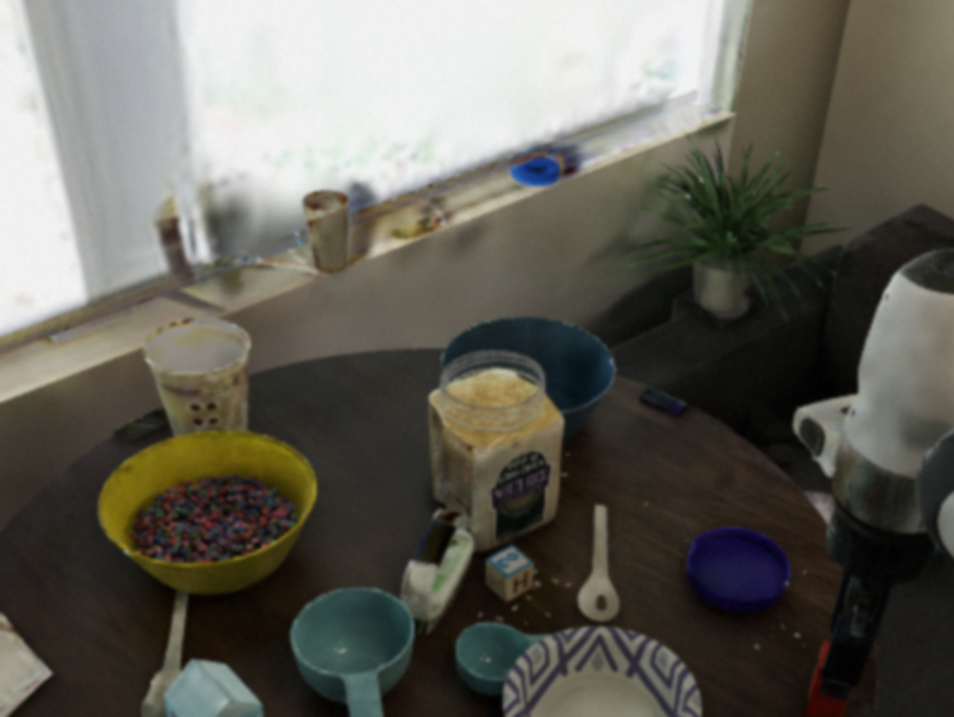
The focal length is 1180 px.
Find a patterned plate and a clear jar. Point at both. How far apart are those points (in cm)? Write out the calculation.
Patterned plate: at (599, 714), depth ≈ 93.3 cm
Clear jar: at (516, 435), depth ≈ 99.6 cm
Offset across the image ≈ 23.5 cm
Depth offset = 99.6 − 93.3 = 6.3 cm
Straight-line distance = √(offset across the image² + depth offset²) = √(23.5² + 6.3²) = 24.3 cm
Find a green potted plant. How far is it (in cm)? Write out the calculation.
Pixel: (719, 233)
Opposite edges: (713, 311), (764, 164)
Span in the image = √((764 − 713)² + (311 − 164)²) = 156 px
Actual span ≈ 28.0 cm
Distance = focal length × actual span / span in the image = 1180 × 28.0 / 156 = 211.8 cm
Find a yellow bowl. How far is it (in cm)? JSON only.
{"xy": [116, 496], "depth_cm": 99.4}
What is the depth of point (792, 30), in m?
2.366
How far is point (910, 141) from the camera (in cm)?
251.6
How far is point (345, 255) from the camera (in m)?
1.773
